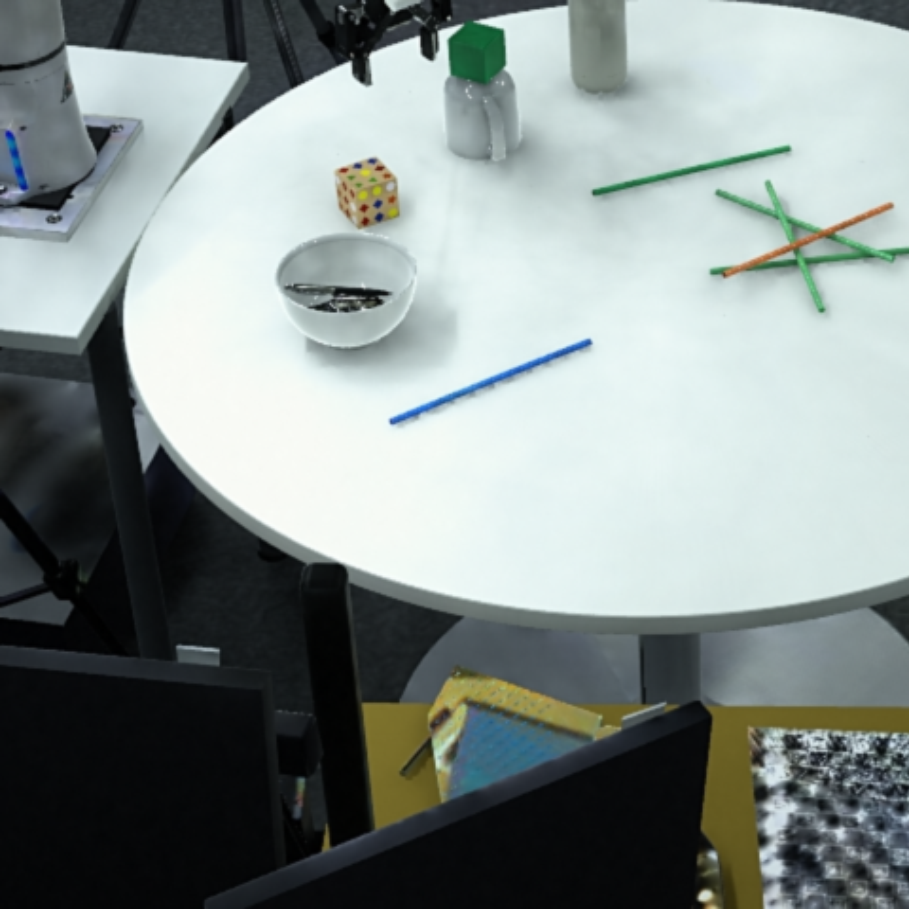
what is distance of the white mug at (466, 120) to the camera
Report lengths in feet. Answer in JSON.
Answer: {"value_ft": 11.6}
Measured side to side, is the white mug at (466, 120) larger than 0.2 feet? Answer in JSON.
Answer: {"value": true}
Check whether the width of the green block at (480, 61) is under 0.5 feet. Answer in JSON.
Answer: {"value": true}
Give the depth of the patterned cube at (362, 196) relative to the camera. Report lengths in feet. Answer in JSON.
Answer: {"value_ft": 11.2}
